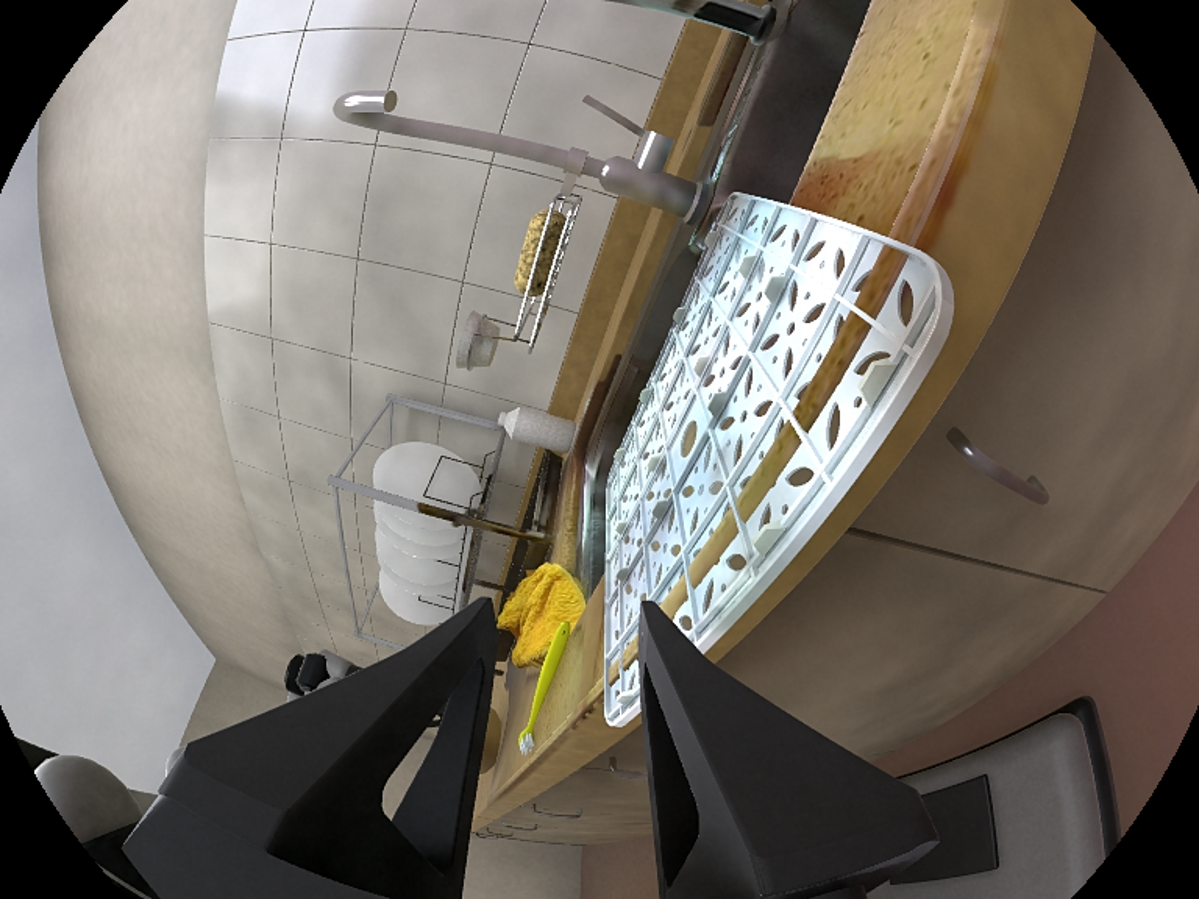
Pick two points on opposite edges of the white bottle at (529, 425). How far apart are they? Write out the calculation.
Actual span ≈ 11.7 cm
Edge pixels: (505, 419), (572, 438)
Span in pixels = √((572 − 505)² + (438 − 419)²) = 70 px
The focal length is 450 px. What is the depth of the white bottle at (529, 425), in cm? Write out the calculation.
Depth = focal length × actual span ÷ span in pixels = 450 × 11.7 ÷ 70 = 75.2 cm
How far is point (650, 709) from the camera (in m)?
0.08
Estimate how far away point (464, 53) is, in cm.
45.4
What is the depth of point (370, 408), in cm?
82.4
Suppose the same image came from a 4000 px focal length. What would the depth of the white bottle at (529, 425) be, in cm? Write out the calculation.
Depth = focal length × actual span ÷ span in pixels = 4000 × 11.7 ÷ 70 = 668.6 cm
